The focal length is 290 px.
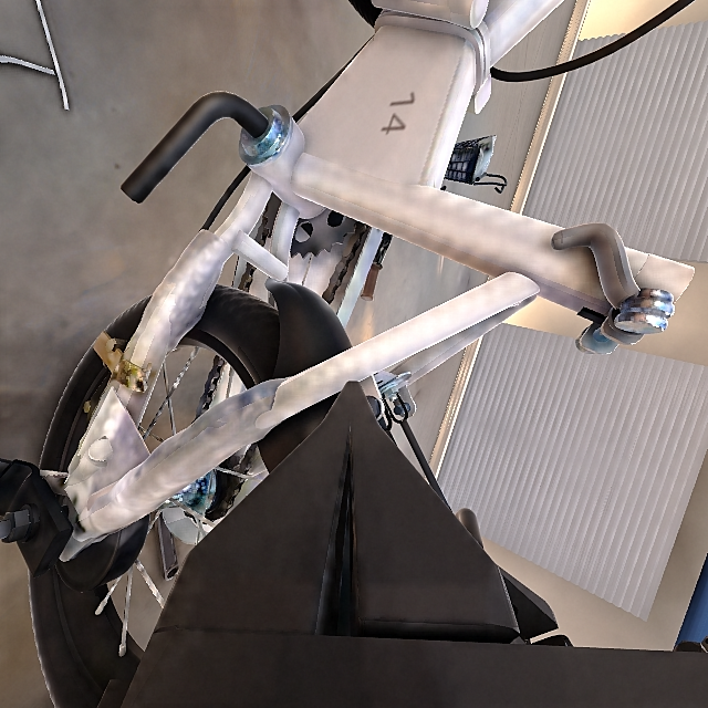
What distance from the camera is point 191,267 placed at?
0.620ft

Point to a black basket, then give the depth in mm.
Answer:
(467,156), 968 mm

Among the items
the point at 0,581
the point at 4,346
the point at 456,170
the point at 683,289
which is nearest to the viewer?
the point at 683,289

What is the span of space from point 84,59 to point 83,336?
0.24m

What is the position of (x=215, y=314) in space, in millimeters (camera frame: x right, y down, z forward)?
(-97, -28, 203)

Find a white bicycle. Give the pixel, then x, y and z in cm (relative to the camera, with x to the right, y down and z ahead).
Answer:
(93,519), at (-14.3, 9.1, 15.8)

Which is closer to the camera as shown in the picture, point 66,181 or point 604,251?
point 604,251

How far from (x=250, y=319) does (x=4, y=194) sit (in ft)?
0.77

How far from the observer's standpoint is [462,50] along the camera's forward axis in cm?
16.8

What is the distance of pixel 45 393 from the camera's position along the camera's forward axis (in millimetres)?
282

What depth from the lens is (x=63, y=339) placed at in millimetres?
282

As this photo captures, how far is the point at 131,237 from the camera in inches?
12.06

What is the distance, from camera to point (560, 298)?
13.8 cm

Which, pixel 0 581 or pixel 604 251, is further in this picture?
pixel 0 581

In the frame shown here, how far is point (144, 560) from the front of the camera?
1.419 feet

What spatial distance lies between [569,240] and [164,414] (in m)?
0.46

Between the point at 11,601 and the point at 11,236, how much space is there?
1.223 ft

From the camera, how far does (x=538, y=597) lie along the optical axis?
0.19m

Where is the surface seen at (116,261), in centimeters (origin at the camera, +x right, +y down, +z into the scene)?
(-24.8, -9.6, 30.2)
